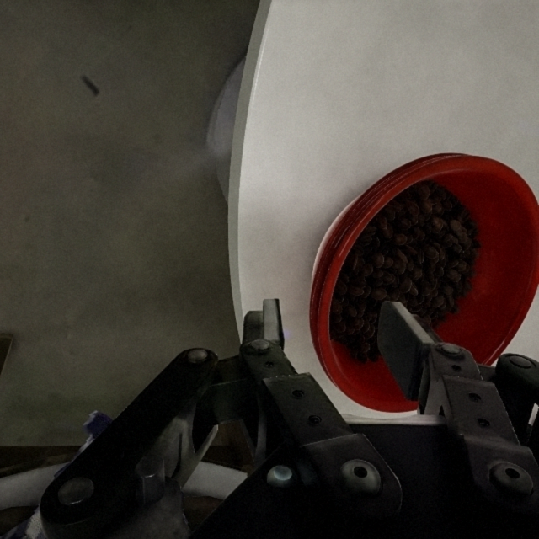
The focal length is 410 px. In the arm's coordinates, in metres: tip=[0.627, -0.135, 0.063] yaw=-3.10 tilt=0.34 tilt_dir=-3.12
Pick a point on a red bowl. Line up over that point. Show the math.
Red bowl: at (502, 188)
Where the gripper would land: (247, 247)
Gap right in the picture ~ 0.138 m
Gap up in the picture ~ 0.046 m
Picture right, in the arm's axes = (cos(yaw), sin(yaw)) = (cos(-3.10), sin(-3.10)) = (-0.999, -0.042)
Picture up, in the arm's axes = (-sin(yaw), cos(yaw)) = (0.042, -0.999)
Move = gap right * picture right + gap up * picture up = 0.138 * (-0.999, -0.042) + 0.046 * (0.042, -0.999) = (-0.136, -0.052) m
Target = tip + move = (0.627, -0.135) + (-0.136, -0.052) = (0.491, -0.187) m
Distance to move = sqrt((-0.136)**2 + (-0.052)**2) = 0.146 m
Lined up before moving (within 0.02 m)? 0.146 >= 0.02, so no
